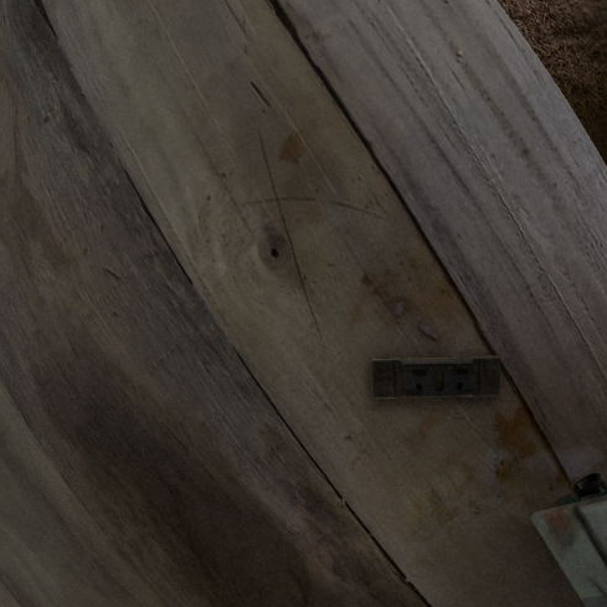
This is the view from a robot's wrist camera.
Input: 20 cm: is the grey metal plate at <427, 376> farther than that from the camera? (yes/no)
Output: Yes.
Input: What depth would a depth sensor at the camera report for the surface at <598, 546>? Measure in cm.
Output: 21.3 cm.
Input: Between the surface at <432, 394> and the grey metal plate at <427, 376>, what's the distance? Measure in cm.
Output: 1.2 cm.
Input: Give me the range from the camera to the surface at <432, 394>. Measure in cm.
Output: 30.9 cm.
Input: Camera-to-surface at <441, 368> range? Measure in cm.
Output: 30.6 cm.
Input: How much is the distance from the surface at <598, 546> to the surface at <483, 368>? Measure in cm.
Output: 13.2 cm.
